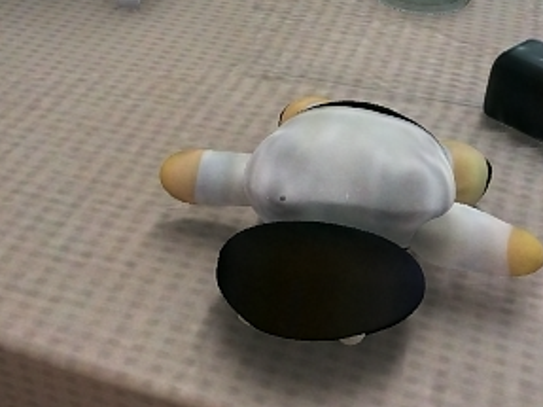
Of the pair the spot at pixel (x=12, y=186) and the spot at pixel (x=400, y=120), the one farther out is the spot at pixel (x=12, y=186).
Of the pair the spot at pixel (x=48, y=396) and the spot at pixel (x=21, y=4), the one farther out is the spot at pixel (x=21, y=4).
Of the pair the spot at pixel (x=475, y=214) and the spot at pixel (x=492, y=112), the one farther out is the spot at pixel (x=492, y=112).
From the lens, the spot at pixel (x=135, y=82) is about 57 cm away.
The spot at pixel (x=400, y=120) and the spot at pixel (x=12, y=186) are 21 cm apart.
